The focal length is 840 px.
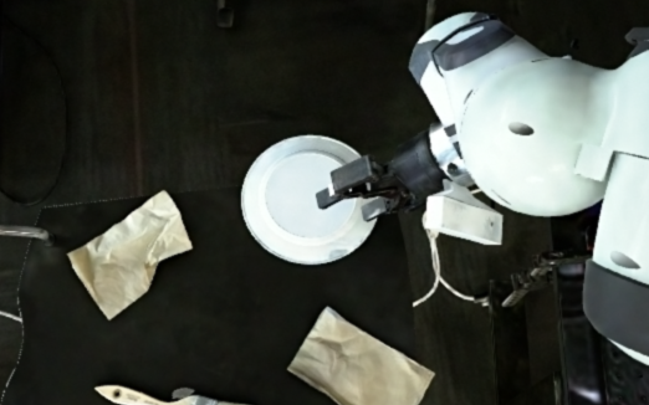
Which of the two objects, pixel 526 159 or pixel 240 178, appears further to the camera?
pixel 240 178

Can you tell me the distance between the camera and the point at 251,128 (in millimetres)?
1994

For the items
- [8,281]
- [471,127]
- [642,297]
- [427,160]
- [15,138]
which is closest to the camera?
[642,297]

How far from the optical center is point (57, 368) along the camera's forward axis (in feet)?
3.52

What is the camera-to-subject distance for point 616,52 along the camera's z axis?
2.08 m

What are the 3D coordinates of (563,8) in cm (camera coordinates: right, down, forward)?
(59.7, -48.6, 212.7)

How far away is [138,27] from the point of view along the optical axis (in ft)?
6.86

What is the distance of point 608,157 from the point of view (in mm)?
484

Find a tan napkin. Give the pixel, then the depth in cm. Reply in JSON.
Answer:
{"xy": [387, 374], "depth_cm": 107.5}

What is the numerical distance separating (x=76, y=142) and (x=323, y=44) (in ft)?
2.12

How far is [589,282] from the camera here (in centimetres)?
48.1

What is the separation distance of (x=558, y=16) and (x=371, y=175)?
1.33 m

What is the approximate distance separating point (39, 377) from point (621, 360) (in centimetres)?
71.7

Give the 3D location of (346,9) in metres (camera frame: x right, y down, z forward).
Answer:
(0.054, -0.486, 2.118)

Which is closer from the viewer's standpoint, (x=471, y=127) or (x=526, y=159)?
(x=526, y=159)

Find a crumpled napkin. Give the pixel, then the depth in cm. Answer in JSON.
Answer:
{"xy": [131, 249], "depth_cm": 112.0}

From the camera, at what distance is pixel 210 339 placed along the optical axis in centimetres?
108.9

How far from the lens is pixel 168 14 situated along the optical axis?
6.910ft

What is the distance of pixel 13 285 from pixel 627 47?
61.32 inches
